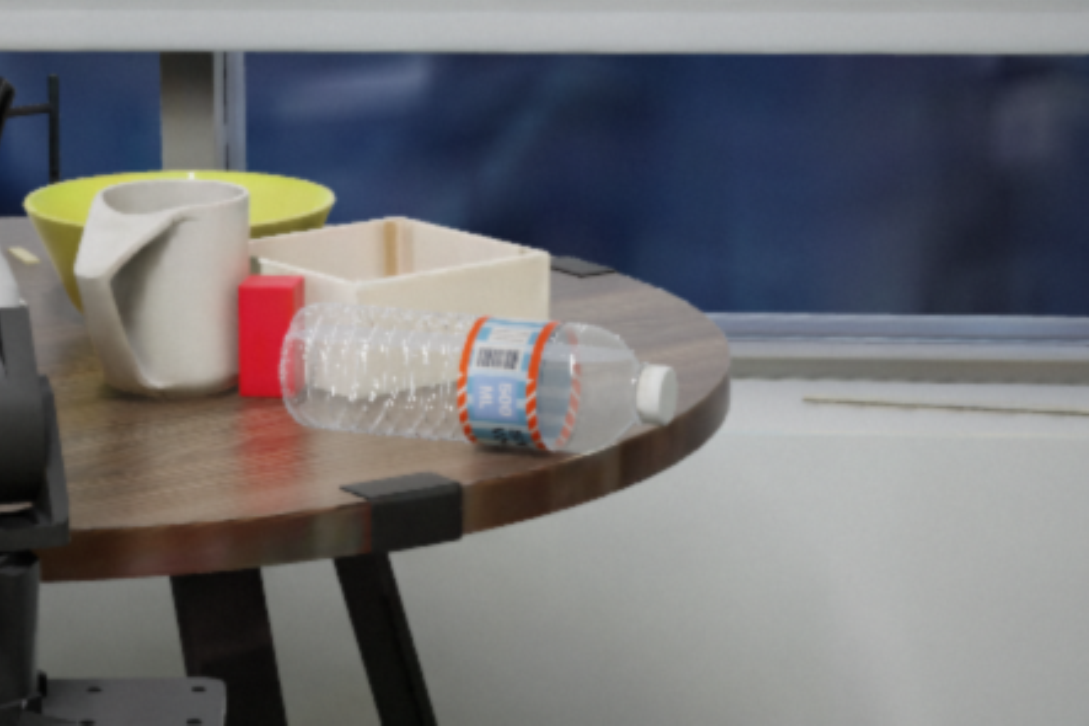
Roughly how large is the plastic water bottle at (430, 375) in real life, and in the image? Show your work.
Actual span ≈ 18.1 cm
Endpoints: (280, 362), (636, 393)
Span in the image = sqrt((636 - 280)^2 + (393 - 362)^2) = 357 px
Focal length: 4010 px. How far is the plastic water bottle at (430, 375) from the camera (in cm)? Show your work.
Distance = focal length * actual span / span in the image = 4010 * 18.1 / 357 = 203.3 cm
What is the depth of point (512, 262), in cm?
212.5
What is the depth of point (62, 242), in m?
2.220
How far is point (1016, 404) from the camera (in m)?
2.863
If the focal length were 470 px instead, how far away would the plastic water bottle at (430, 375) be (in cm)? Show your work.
Distance = focal length * actual span / span in the image = 470 * 18.1 / 357 = 23.8 cm
